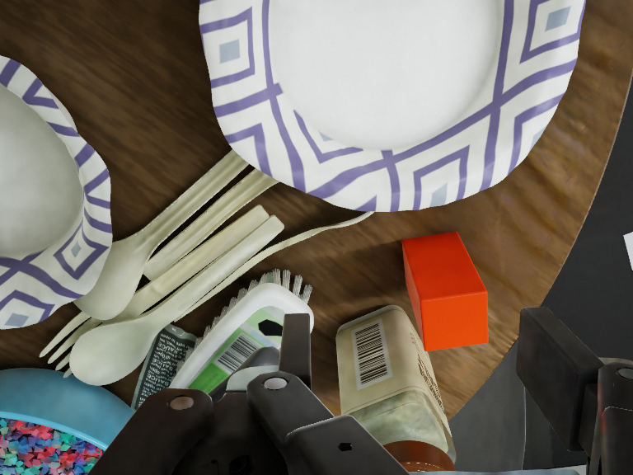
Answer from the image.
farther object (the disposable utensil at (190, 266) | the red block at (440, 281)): disposable utensil
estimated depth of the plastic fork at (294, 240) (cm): 29.6
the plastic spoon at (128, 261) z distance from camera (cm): 30.1
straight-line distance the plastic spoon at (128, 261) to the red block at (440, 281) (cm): 15.8
